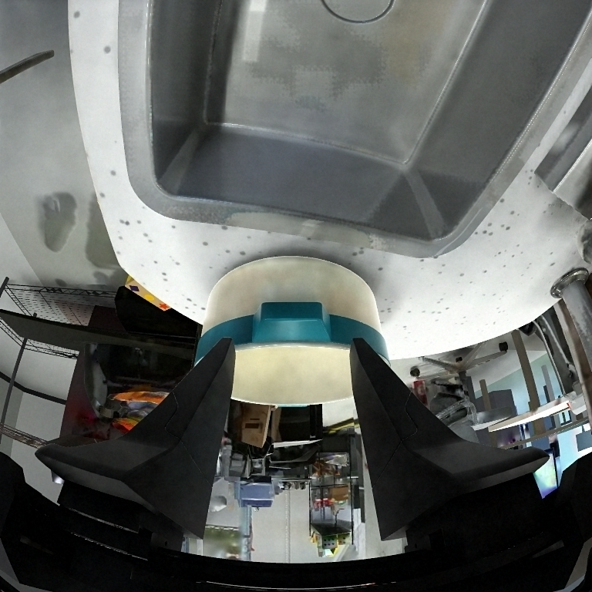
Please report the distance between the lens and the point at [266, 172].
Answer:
~15.1 cm
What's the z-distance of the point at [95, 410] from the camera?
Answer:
~93.2 cm
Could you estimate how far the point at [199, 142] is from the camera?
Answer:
~15.1 cm
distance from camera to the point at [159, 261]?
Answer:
~17.5 cm
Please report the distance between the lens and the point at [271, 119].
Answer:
~16.2 cm
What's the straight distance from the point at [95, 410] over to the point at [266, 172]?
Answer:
~122.1 cm
